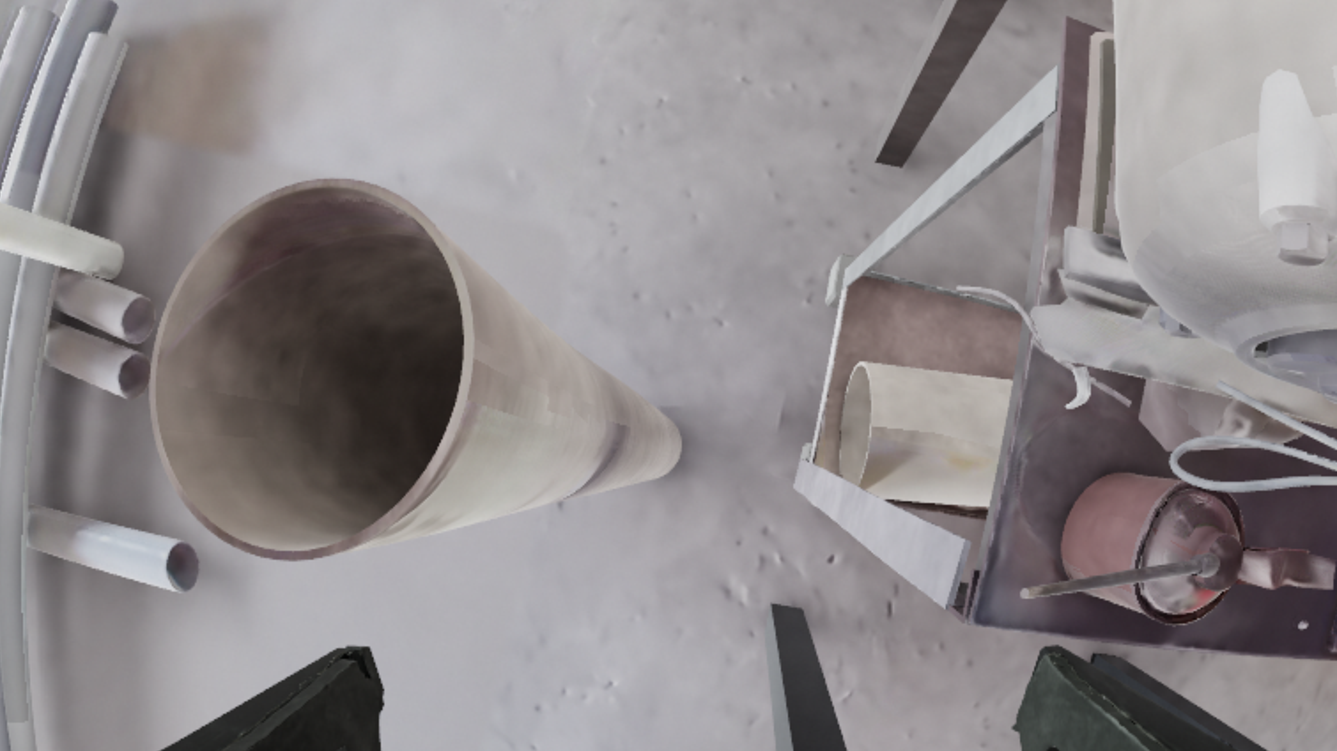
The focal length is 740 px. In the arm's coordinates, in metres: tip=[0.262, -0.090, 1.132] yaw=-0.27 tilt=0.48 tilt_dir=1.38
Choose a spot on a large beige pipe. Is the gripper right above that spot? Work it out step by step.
Large beige pipe: at (344, 433)
Spot straight below the gripper: (738, 443)
Gap right in the image ≈ -0.174 m
Gap up in the image ≈ 0.031 m
Image right, in the arm's axes = (cos(yaw), sin(yaw)) = (cos(-0.27), sin(-0.27)) = (0.964, -0.267)
Image up, in the arm's axes = (-sin(yaw), cos(yaw)) = (0.267, 0.964)
Move = gap right × image right + gap up × image up = -0.174 × (0.964, -0.267) + 0.031 × (0.267, 0.964) = (-0.159, 0.076) m
Goal = tip + move = (0.262, -0.090) + (-0.159, 0.076) = (0.103, -0.014) m
Length of the move = √((-0.159)² + 0.076²) = 0.176 m
Lined up (within 0.02 m)? 0.176 ≥ 0.02, so no
